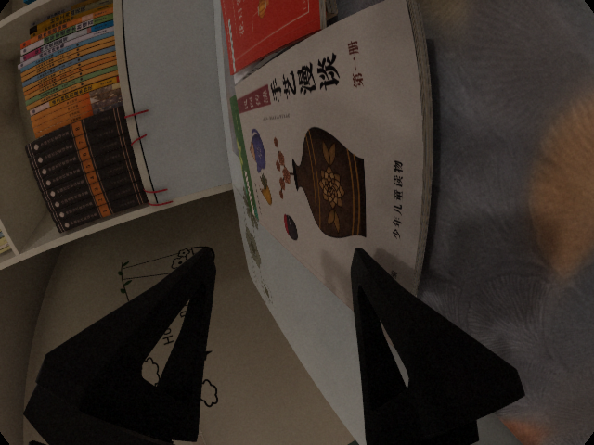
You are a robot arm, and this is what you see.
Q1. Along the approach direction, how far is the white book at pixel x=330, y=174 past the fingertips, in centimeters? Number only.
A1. 5.2

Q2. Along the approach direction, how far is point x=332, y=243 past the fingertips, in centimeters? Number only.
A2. 4.5

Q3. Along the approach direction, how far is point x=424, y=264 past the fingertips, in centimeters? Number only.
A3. 1.1

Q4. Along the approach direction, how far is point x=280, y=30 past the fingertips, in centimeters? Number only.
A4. 13.1

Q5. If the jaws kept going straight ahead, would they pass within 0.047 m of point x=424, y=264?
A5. no

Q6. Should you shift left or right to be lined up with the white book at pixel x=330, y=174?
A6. right

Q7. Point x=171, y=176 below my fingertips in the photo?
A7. no

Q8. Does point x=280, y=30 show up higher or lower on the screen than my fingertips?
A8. higher

